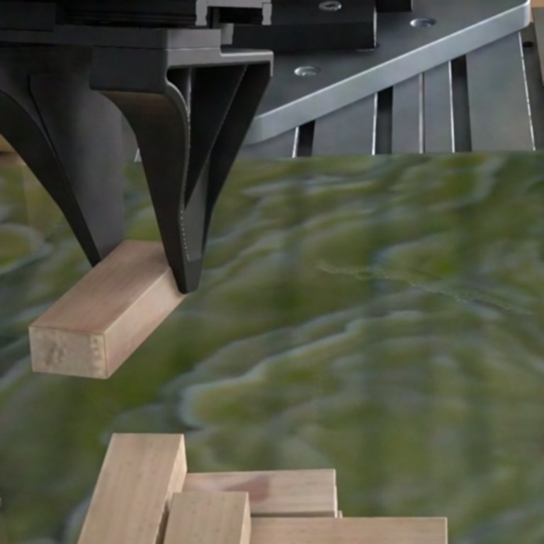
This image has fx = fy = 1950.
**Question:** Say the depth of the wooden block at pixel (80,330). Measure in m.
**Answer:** 0.566

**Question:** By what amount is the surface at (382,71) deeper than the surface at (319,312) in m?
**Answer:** 0.200

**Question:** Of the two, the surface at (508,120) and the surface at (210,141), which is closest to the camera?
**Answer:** surface at (210,141)

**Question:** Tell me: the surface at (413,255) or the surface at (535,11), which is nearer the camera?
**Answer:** surface at (413,255)

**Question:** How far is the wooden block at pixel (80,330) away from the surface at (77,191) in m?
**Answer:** 0.052

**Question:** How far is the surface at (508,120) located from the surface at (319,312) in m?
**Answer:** 0.214

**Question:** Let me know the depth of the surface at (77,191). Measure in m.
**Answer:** 0.597

